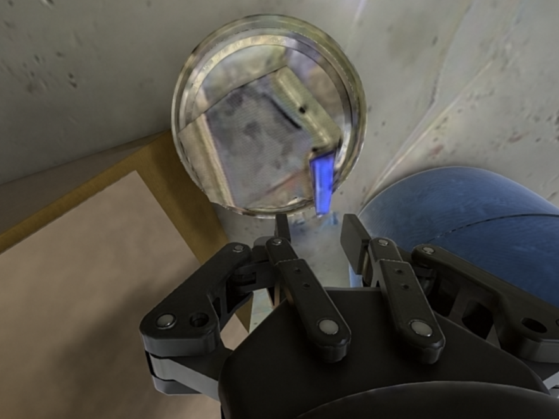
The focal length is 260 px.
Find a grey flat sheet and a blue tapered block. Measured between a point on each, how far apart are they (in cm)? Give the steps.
Grey flat sheet: at (260, 137), depth ≈ 20.5 cm
Blue tapered block: at (321, 184), depth ≈ 21.6 cm
Difference in the image plane ≈ 6.2 cm
Depth difference = 21.6 − 20.5 = 1.1 cm
Straight-line distance = √(difference in the image plane² + depth difference²) = √(6.2² + 1.1²) = 6.3 cm
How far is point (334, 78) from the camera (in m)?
0.19
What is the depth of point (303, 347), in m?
0.07
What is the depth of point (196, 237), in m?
0.28
